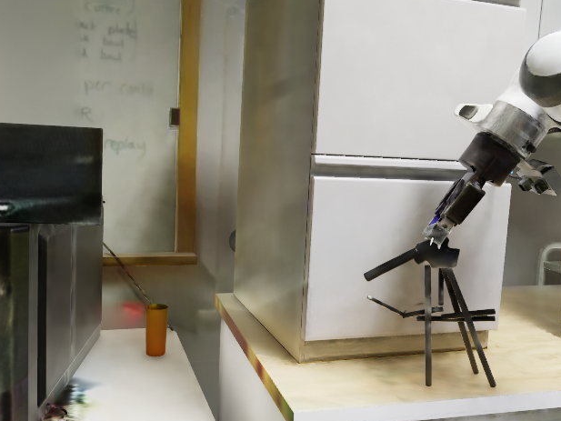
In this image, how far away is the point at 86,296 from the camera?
140.1 cm

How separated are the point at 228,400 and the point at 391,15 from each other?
0.87 m

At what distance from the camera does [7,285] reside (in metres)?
0.99

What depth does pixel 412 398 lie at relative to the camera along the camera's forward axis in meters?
0.88

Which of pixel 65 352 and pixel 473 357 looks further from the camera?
pixel 65 352

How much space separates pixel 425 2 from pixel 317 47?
0.20 meters

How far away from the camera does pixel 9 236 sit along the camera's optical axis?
3.234 feet

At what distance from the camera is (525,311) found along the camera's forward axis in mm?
1400

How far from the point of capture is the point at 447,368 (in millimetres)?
1008

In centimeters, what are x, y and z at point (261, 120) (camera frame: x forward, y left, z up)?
(122.1, 3.9, 18.4)

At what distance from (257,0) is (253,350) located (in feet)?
2.36

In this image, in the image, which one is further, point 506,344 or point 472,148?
point 506,344

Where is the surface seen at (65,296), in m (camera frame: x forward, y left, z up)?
(1.221, 0.439, -0.177)

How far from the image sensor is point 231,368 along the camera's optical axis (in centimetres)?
129.4

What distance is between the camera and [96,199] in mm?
1033

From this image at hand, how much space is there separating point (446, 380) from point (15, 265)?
73.4 cm

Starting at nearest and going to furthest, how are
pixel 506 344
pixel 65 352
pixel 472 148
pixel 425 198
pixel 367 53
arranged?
pixel 472 148 → pixel 367 53 → pixel 425 198 → pixel 506 344 → pixel 65 352
